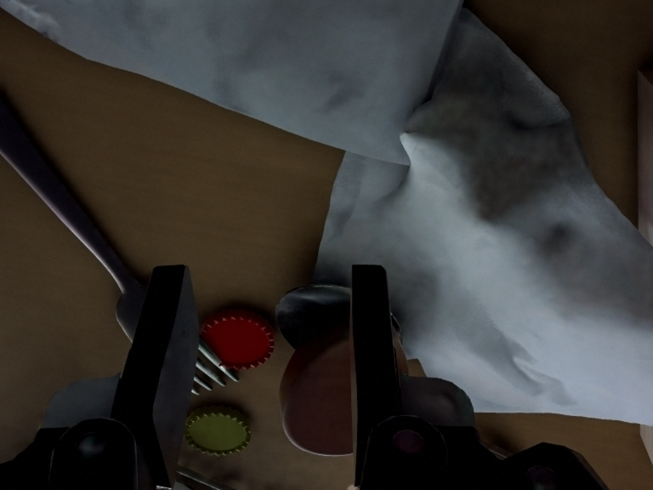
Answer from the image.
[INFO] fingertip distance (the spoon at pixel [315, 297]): 5.8 inches
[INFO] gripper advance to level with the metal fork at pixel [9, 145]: 4.5 inches
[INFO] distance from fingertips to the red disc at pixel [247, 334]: 6.7 inches
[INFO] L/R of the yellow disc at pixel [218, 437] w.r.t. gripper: Left
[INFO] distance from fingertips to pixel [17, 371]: 9.2 inches
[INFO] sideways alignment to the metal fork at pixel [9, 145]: Left by 4.0 inches
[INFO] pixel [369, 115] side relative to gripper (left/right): Right
